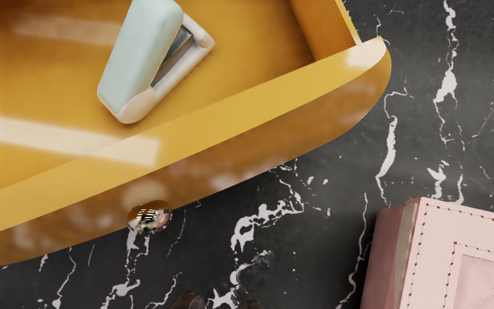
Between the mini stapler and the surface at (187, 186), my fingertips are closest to the surface at (187, 186).
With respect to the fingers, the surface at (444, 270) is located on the right.
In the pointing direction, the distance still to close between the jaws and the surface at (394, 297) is 3.9cm.
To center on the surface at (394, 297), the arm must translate right.
